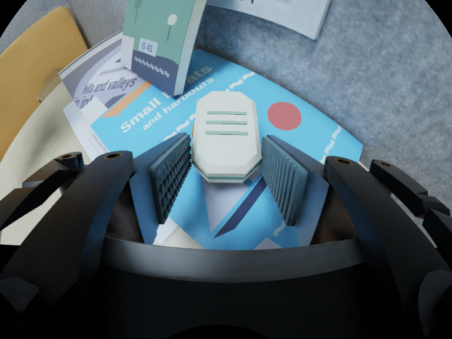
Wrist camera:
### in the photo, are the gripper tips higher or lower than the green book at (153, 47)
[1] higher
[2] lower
2

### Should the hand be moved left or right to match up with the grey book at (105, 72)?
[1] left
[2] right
1

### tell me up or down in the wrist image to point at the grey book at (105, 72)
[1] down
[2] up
2

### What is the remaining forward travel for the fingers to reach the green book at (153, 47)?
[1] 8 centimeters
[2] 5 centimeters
1

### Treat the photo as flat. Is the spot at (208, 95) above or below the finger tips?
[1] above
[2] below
1

